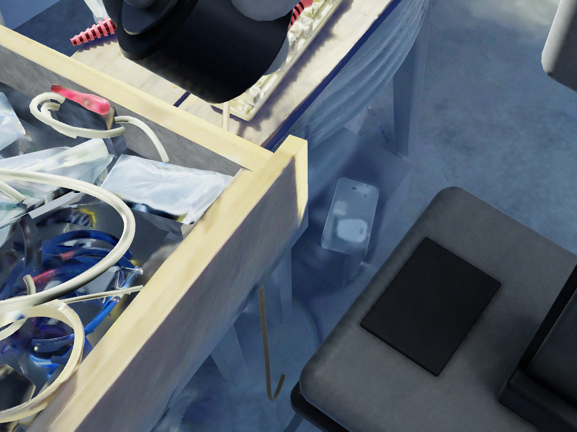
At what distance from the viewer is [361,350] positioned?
1.47 meters

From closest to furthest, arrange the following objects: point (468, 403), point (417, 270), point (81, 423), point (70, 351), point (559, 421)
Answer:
point (81, 423) < point (70, 351) < point (559, 421) < point (468, 403) < point (417, 270)

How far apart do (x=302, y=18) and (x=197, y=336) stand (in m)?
0.42

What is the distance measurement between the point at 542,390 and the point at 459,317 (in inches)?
7.61

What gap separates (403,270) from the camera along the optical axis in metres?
1.53

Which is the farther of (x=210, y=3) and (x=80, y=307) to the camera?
(x=80, y=307)

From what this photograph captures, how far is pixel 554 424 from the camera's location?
4.433 feet

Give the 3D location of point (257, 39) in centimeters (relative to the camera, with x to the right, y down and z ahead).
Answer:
(-1.7, -9.6, 49.7)

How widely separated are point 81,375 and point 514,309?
36.11 inches

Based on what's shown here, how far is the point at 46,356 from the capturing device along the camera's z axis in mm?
831

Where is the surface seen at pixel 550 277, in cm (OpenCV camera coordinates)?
(43.4, 10.1, 152.9)

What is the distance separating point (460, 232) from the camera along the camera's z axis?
157.2cm

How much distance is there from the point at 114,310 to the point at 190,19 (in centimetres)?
44.5

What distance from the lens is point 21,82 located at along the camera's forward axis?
3.210 ft

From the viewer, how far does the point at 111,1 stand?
56.1 centimetres

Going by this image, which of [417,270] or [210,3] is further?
[417,270]

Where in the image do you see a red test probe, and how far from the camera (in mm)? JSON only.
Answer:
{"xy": [95, 31], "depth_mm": 1087}

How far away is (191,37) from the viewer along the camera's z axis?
18.97 inches
